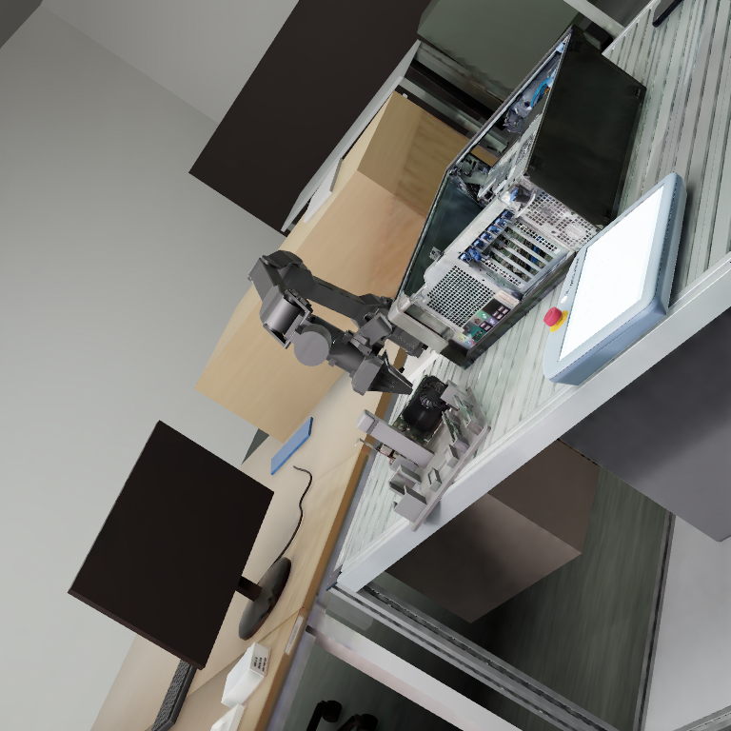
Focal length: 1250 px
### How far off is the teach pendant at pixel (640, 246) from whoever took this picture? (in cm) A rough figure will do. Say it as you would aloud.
One hundred seventy centimetres

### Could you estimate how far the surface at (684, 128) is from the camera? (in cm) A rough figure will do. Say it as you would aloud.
One hundred ninety-three centimetres

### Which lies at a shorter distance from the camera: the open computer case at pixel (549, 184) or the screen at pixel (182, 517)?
The open computer case

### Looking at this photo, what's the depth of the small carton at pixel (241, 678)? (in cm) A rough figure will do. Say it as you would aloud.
Two hundred fifty-five centimetres

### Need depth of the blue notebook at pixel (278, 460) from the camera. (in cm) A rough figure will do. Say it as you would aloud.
Three hundred sixty-six centimetres

